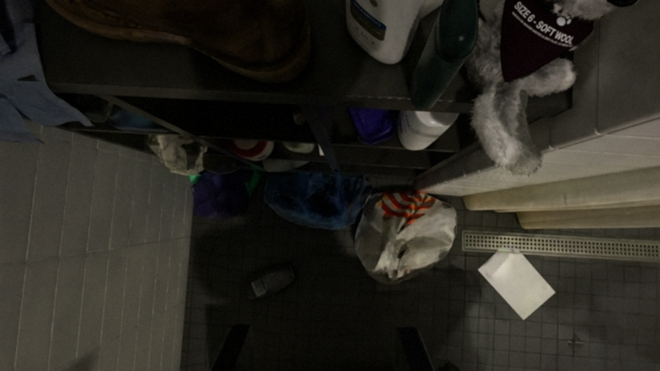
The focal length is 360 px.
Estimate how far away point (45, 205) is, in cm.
68.7
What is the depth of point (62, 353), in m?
0.745
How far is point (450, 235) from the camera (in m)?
1.150
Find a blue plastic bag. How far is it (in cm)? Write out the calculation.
Location: (281, 194)
Edges: (266, 181), (362, 208)
Size in the image = √((362 - 266)² + (208 - 181)²) = 100 px
True size ≈ 31.7 cm
Distance = focal length · true size / size in the image = 360 · 31.7 / 100 = 114.1 cm
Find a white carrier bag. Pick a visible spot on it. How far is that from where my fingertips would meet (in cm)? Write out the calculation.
Where the fingertips would meet: at (324, 347), depth ≈ 12.5 cm
White carrier bag: at (401, 241), depth ≈ 108.9 cm
Forward = object depth - fingertip depth = 108.9 - 12.5 = 96.4 cm
Right of the fingertips ≈ 21.5 cm
Down from the fingertips ≈ 11.3 cm
Distance = √(forward² + right² + down²) = √(96.4² + 21.5² + 11.3²) = 99.4 cm
